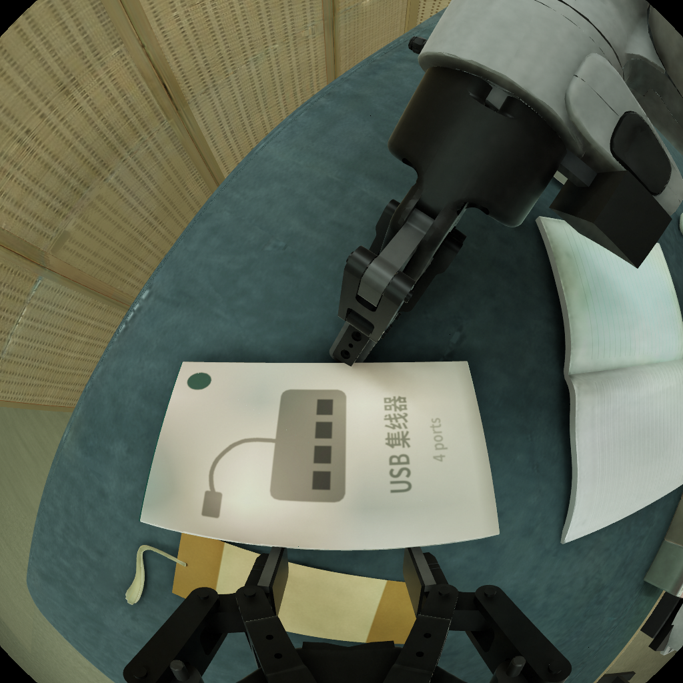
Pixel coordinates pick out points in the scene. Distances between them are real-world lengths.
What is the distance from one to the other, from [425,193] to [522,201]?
1.63 inches

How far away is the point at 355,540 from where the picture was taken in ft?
0.427

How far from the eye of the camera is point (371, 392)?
7.20 inches

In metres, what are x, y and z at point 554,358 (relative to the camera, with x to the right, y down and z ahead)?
(0.173, 0.014, 0.215)

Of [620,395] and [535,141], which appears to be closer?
[535,141]

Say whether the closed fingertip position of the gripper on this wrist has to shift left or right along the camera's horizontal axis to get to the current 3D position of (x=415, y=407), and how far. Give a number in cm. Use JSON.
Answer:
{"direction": "right", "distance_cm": 4.1}

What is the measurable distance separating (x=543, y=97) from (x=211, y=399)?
0.725 ft

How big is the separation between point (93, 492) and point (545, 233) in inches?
18.33

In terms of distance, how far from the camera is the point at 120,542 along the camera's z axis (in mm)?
190

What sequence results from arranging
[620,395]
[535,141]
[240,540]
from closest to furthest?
[535,141] < [240,540] < [620,395]

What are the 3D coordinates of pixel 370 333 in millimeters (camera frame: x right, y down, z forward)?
(14, -4, 155)

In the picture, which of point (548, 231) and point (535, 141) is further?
point (548, 231)

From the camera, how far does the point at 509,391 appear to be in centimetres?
21.2

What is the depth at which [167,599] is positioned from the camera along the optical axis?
7.11 inches

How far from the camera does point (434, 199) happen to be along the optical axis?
4.25 inches

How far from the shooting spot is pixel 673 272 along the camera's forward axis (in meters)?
0.231

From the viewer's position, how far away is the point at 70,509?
19.4 centimetres

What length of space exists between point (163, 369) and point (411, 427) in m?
0.187

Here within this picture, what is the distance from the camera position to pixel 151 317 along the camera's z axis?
0.226m

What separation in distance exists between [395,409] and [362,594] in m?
0.152

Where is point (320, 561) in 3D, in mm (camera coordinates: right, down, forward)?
(-15, 161, 191)

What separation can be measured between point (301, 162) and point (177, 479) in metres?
0.265

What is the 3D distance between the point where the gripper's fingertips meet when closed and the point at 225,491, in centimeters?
7.3

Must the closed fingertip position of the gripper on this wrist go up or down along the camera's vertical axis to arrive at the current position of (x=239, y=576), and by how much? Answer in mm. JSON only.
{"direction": "down", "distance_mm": 62}

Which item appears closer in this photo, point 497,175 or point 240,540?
point 497,175

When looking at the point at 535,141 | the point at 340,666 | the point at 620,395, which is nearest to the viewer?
the point at 340,666

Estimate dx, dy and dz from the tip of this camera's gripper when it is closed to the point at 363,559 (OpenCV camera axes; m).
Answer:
(0.013, 0.043, 0.054)
